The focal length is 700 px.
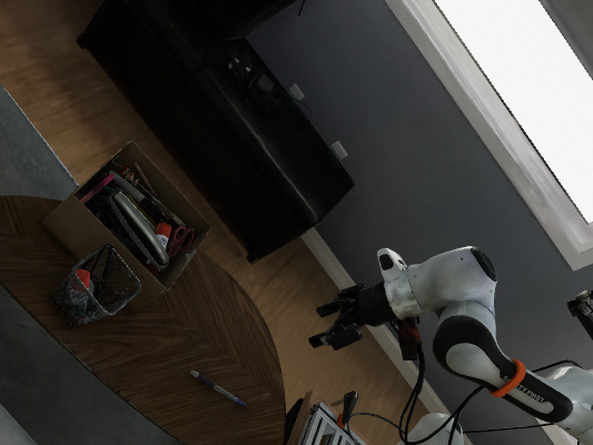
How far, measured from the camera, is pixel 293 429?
1.77 m

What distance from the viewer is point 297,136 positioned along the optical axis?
9.558 ft

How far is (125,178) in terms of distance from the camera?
4.509 ft

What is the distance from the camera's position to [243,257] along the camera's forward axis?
3.01 metres

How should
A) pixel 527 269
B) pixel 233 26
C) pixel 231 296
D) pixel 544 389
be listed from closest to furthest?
pixel 544 389 → pixel 231 296 → pixel 233 26 → pixel 527 269

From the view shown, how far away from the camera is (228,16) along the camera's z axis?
2701mm

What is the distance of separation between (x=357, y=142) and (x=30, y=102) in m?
1.33

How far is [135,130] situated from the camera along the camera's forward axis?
288.9cm

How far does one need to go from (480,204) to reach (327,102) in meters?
0.77

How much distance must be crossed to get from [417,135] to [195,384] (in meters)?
1.85

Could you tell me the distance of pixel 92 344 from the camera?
1198 mm

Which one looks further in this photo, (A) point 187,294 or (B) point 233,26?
(B) point 233,26

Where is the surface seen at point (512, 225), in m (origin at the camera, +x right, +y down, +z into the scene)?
(0.883, 0.011, 2.886)

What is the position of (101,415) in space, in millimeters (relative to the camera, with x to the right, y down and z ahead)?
(-469, 465, 1679)

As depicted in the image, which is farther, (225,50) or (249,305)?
(225,50)

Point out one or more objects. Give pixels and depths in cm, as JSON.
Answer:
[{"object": "pen", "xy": [240, 402], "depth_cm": 137.3}]

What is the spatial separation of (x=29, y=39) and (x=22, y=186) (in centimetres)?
111.7

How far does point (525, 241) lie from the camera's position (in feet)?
9.49
